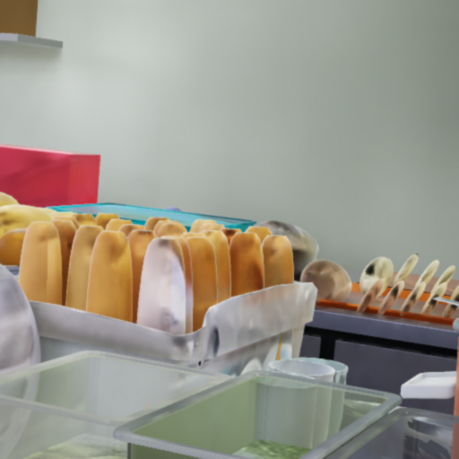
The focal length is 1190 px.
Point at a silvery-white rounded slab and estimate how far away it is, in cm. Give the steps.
Location: (168, 271)
Opposite edges: (139, 286), (185, 286)
Span in the image = 185 - 139 = 46 px
True span ≈ 5.2 cm
Depth = focal length · true span / span in the image = 1190 · 5.2 / 46 = 134.5 cm
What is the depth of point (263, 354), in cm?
151.5
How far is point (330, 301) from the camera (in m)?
2.734
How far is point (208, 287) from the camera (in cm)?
142.9
